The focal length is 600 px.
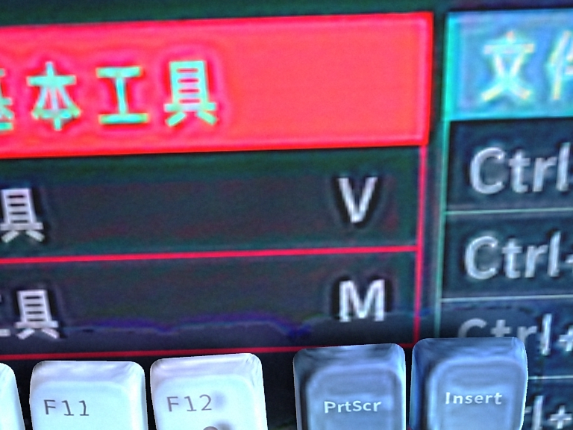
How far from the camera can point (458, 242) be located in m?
0.096

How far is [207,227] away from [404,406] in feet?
0.134

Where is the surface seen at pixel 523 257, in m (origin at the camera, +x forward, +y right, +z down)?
(0.096, 0.038, 0.007)

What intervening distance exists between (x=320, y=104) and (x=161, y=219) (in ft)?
0.099

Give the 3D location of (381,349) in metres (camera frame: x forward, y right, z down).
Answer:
(0.092, 0.014, 0.020)

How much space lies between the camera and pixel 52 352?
0.101 meters

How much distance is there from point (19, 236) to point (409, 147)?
6.2 cm

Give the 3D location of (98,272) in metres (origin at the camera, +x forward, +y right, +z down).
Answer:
(0.097, -0.030, 0.009)

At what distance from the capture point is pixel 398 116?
0.295ft

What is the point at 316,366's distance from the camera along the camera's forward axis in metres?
0.090

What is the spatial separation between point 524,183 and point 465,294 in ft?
0.066

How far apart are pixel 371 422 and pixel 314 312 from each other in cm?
1.9

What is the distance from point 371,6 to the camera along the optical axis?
0.280ft

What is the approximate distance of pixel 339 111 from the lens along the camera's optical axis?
0.090 meters

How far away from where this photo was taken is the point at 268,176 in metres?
0.092

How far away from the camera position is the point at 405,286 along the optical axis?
9.8 cm

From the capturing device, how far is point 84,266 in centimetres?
9.6

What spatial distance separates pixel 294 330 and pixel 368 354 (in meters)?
0.014
